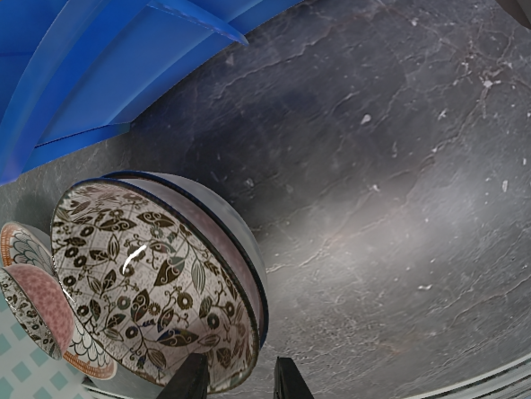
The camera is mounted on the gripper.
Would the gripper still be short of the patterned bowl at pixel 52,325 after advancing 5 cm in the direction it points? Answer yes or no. yes
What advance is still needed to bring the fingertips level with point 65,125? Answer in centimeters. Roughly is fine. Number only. 5
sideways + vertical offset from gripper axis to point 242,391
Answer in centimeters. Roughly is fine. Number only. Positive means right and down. [-1, 16]
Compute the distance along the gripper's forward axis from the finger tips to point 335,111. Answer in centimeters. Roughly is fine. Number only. 7
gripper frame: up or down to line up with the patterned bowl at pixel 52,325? down
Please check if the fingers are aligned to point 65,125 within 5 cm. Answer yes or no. no
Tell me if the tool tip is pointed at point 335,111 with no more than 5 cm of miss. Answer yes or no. no
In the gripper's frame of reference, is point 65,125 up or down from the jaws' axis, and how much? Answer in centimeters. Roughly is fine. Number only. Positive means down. -8
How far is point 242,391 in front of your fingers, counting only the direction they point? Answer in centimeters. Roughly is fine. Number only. 9
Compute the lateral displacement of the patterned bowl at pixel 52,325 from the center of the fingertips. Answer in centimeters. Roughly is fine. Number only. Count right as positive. -18
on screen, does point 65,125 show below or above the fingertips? above
